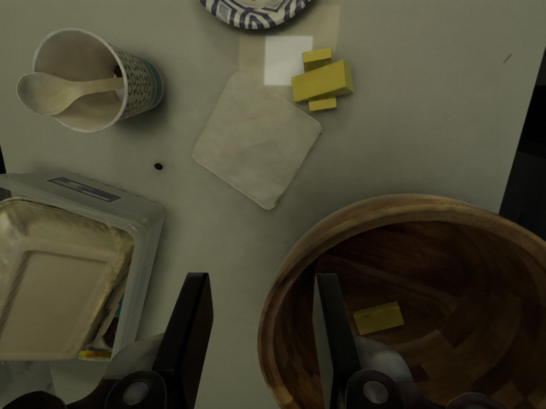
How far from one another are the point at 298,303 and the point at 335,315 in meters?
0.349

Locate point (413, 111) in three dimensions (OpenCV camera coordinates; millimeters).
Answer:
(162, -108, 385)

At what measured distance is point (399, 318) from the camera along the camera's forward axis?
17.16 inches

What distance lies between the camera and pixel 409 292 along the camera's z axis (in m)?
0.438

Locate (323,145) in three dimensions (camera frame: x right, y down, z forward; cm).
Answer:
(6.1, -7.2, 40.7)

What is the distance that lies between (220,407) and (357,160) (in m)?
0.467

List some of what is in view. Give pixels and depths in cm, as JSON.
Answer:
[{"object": "yellow block", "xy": [335, 84], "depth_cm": 34.6}, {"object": "cream spoon", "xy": [38, 89], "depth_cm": 29.9}, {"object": "white napkin", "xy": [259, 154], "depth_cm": 41.7}]

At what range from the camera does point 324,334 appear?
9.1cm

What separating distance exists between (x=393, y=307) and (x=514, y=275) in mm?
141

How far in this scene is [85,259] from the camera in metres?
0.364

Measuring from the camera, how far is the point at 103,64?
14.62 inches

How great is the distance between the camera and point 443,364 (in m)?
0.425

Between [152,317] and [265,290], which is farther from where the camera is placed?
[152,317]

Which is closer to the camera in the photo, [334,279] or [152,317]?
[334,279]

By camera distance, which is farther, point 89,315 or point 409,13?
point 89,315

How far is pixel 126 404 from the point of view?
0.068 m

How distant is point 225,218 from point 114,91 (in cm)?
20.6

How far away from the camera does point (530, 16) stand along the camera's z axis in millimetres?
345
